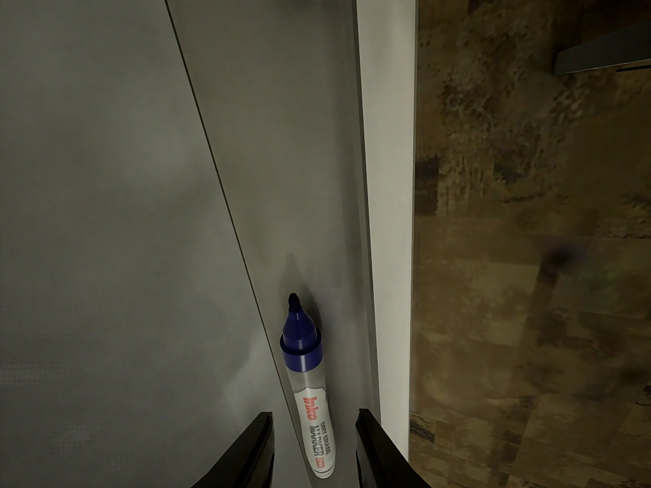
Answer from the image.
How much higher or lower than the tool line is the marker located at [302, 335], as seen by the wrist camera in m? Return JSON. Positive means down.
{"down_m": -0.030}
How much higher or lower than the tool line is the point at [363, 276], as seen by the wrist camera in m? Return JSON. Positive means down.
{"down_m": -0.054}
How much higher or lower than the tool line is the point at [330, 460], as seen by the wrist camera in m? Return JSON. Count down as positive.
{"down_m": 0.059}
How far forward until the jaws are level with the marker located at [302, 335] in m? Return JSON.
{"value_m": 0.014}
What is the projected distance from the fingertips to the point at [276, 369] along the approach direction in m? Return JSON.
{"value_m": 0.050}
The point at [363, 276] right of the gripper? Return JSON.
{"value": true}
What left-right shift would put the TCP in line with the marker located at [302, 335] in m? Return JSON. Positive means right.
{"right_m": -0.006}
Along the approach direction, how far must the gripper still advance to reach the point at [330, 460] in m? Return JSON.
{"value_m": 0.040}
